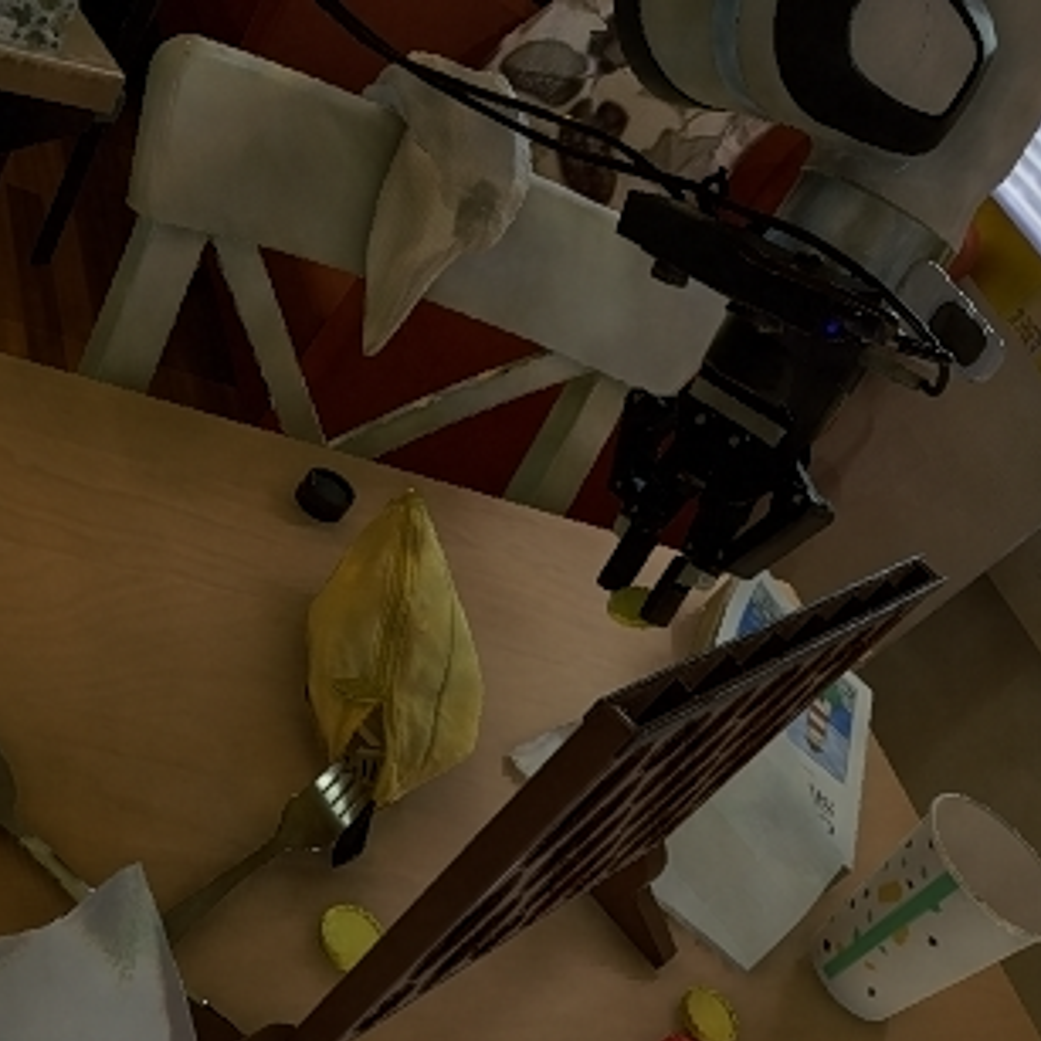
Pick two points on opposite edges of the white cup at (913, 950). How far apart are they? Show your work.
True size ≈ 13.1 cm
Endpoints: (851, 1013), (1023, 841)
Apparent size = √((1023 - 851)² + (1013 - 841)²) = 243 px
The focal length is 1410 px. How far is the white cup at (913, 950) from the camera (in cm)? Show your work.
Depth = focal length × true size / apparent size = 1410 × 13.1 / 243 = 76.0 cm
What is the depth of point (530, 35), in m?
2.007
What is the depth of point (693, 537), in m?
0.722
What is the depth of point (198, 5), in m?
2.233
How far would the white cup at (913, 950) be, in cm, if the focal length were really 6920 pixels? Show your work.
Depth = focal length × true size / apparent size = 6920 × 13.1 / 243 = 373.1 cm
